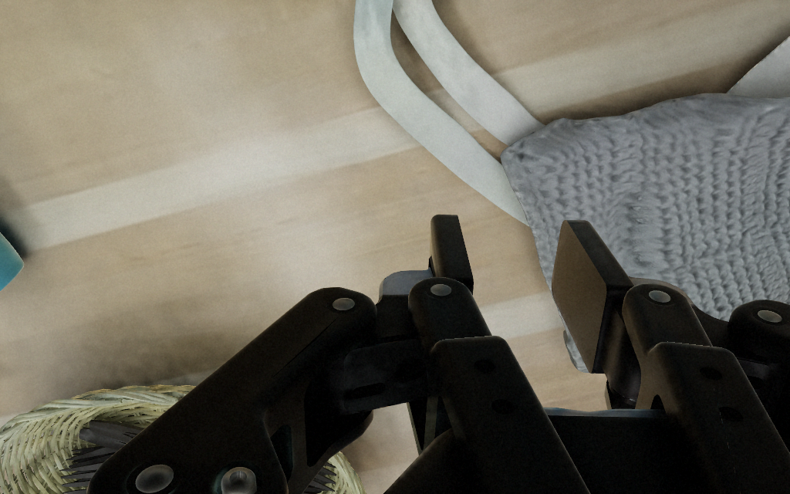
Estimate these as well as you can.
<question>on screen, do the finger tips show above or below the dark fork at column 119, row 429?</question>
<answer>Above</answer>
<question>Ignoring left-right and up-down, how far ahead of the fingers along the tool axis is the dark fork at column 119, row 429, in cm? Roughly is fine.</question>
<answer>About 17 centimetres</answer>
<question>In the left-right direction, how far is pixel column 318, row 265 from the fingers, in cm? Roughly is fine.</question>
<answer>7 centimetres left</answer>
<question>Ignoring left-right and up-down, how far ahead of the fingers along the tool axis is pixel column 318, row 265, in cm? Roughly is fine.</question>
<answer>About 19 centimetres</answer>
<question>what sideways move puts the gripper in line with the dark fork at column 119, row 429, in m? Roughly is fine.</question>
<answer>0.21 metres left</answer>
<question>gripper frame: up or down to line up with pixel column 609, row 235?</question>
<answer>Down</answer>
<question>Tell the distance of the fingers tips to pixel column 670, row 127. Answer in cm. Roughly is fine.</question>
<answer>About 18 centimetres</answer>
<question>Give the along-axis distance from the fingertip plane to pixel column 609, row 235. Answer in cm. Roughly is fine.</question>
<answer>About 16 centimetres</answer>
